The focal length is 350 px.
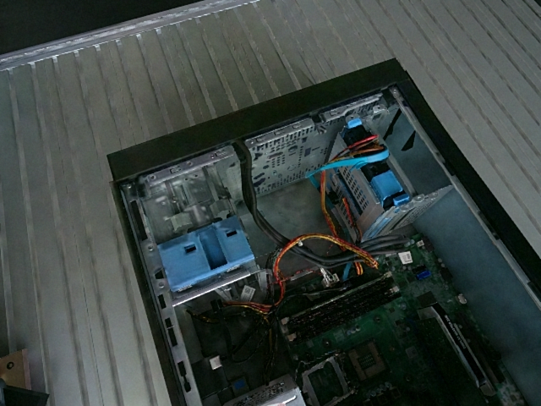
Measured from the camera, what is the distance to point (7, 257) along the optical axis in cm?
51.6

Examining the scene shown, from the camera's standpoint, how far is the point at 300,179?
0.542 meters

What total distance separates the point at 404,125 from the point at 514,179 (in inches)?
9.76

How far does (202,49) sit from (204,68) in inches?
1.79

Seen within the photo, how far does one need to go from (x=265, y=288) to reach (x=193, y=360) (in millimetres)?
121

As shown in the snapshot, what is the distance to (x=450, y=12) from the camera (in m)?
0.695

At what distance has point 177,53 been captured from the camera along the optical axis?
64.9 cm

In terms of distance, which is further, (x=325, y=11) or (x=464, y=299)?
(x=325, y=11)

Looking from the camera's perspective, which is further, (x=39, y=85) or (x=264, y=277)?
(x=39, y=85)

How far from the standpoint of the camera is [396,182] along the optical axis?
374mm

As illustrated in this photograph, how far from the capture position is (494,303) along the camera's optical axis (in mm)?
409

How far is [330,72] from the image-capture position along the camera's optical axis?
2.078 ft

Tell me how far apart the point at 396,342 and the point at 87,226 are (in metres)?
0.477

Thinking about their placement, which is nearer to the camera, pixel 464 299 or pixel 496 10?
pixel 464 299

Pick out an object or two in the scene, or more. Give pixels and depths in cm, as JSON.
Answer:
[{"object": "graphics card", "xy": [460, 375], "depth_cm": 38.1}]

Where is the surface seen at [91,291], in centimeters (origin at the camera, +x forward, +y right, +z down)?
(48.6, -25.1, 12.4)

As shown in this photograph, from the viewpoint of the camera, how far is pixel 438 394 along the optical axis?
422mm

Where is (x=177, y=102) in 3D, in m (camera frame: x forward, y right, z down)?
(0.607, -0.162, -0.176)
